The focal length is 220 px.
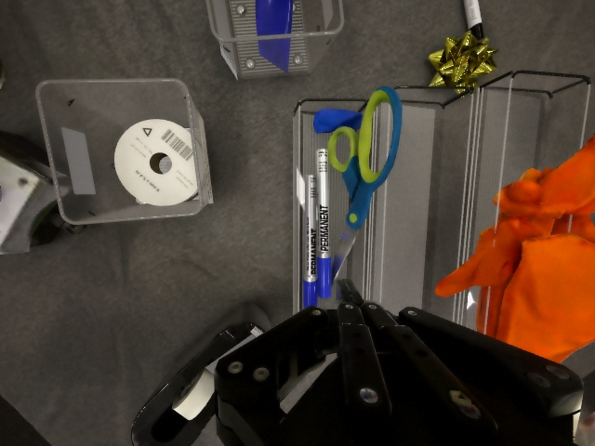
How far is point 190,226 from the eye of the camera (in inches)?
9.73

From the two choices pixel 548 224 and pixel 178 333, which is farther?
pixel 178 333

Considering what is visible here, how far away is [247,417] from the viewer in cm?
6.8

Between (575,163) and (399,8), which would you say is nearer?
(575,163)

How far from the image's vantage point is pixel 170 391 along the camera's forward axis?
0.210 m

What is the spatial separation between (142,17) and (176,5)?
0.036 m

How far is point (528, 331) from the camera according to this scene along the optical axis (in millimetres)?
170

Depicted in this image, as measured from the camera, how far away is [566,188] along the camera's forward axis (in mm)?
172

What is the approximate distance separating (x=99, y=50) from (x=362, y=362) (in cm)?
34.0

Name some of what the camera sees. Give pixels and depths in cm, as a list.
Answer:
- marker (310, 232): 23.9 cm
- white ribbon spool (158, 139): 21.2 cm
- gold bow (450, 67): 24.1 cm
- clear bin (75, 163): 17.3 cm

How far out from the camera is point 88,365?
0.823 ft

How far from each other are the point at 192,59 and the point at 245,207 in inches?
6.39

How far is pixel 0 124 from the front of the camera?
215 millimetres

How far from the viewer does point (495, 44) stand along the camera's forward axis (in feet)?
0.878

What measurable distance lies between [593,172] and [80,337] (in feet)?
1.653

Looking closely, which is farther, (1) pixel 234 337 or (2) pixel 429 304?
(2) pixel 429 304

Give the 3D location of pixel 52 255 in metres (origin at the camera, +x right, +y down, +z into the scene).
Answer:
(-0.260, 0.034, 0.234)

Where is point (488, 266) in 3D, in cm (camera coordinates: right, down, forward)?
(15.8, 3.6, 18.2)
